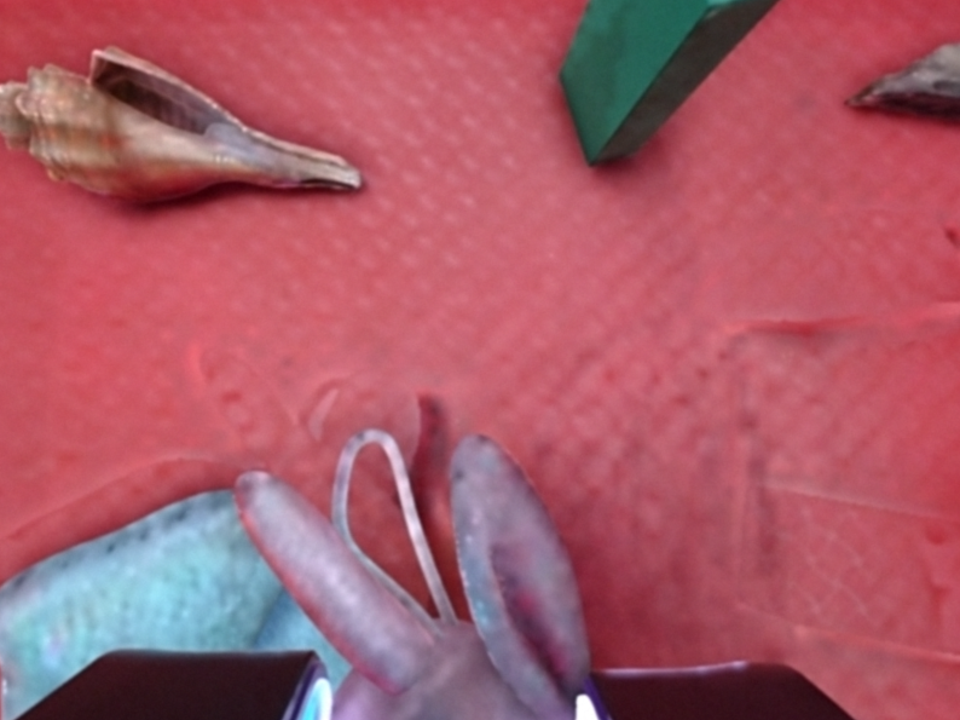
Operator: Quick check: fingertips to the shell, along the approach axis, how far? A rough figure will do.
Robot: ~3 centimetres
Operator: On the wrist camera, does the arm need to shift up or down to be pointed dead at the green block?
Robot: Up
Operator: sideways move needed to align with the green block? A rough figure will do.
Robot: 4 centimetres right
Operator: left or right to line up w/ the shell?
Robot: Left
Operator: The shell - up or down from the gripper axis in the wrist image?
Robot: Up
Operator: How far in front of the tool tip does the green block sit along the tool axis, ignoring sideways offset? A rough figure will do.
Robot: ~1 centimetre
